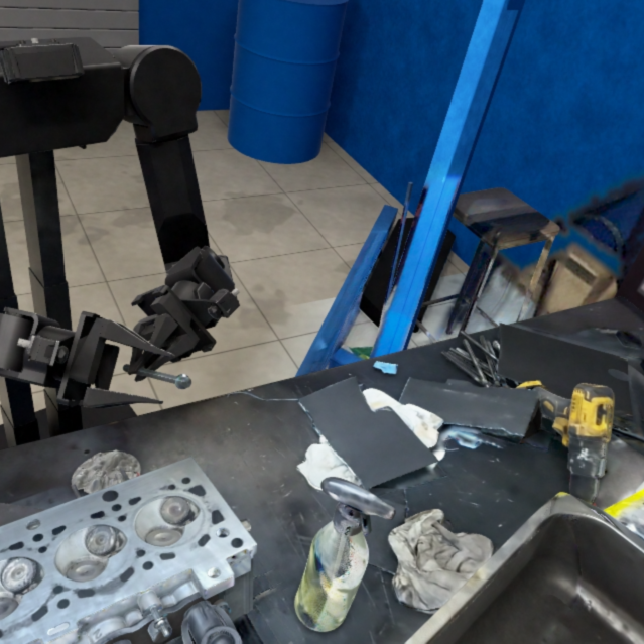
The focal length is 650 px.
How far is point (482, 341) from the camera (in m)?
1.352
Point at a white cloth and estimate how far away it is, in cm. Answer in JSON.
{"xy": [414, 416], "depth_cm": 110.4}
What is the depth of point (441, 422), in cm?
110.7
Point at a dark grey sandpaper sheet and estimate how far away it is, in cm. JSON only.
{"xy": [399, 452], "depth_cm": 104.3}
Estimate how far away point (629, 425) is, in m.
1.225
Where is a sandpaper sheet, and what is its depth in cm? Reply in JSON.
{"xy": [474, 398], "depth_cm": 115.7}
